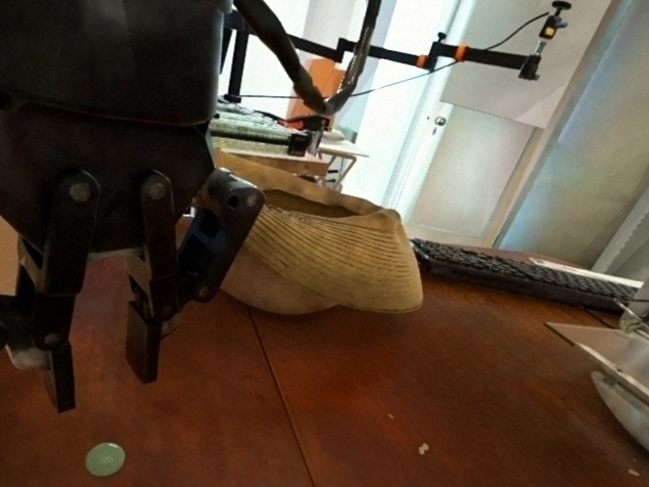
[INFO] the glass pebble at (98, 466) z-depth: 17.3 centimetres
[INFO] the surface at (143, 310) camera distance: 16.8 centimetres
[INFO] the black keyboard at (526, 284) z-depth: 58.6 centimetres
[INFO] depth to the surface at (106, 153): 12.3 centimetres
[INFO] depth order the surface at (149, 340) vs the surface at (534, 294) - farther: the surface at (534, 294)
